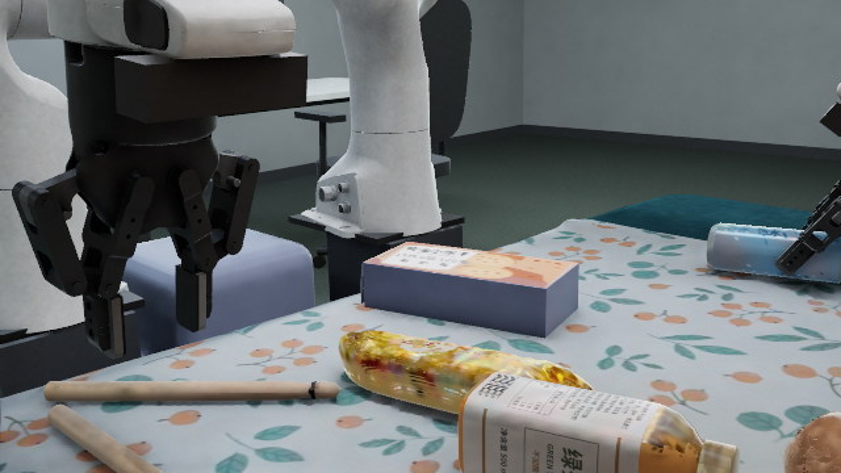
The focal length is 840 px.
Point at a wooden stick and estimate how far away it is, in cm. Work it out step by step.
Pixel: (146, 394)
Opposite edges: (43, 391), (338, 391)
Size in pixels = 338 - 43 = 295 px
Physical size: about 23.5 cm
Distance = focal length * physical size / size in pixels = 840 * 23.5 / 295 = 66.9 cm
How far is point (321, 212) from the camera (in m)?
1.253
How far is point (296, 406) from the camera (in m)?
0.654
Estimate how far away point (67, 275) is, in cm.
42.5
